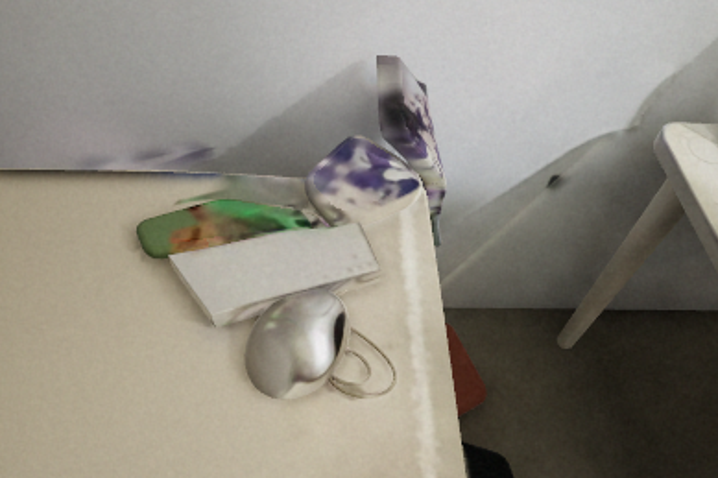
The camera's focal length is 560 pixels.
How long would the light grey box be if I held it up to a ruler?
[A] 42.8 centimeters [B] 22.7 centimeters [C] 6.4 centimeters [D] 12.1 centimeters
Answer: B
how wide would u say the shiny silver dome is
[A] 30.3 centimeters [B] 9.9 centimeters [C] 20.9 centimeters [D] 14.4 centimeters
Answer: D
